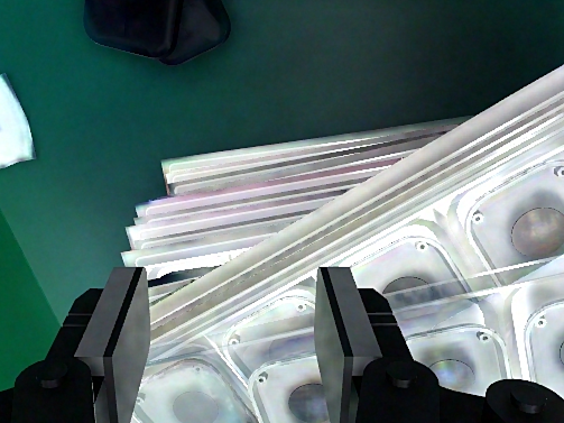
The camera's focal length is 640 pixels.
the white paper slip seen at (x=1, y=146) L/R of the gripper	left
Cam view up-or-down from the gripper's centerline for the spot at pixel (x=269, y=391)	down
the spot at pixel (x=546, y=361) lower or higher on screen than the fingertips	lower
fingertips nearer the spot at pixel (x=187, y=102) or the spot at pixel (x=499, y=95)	spot at pixel (x=187, y=102)
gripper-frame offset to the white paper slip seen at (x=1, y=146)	left by 12.5 cm; down by 2.2 cm; forward by 20.3 cm
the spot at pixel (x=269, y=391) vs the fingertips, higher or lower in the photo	lower
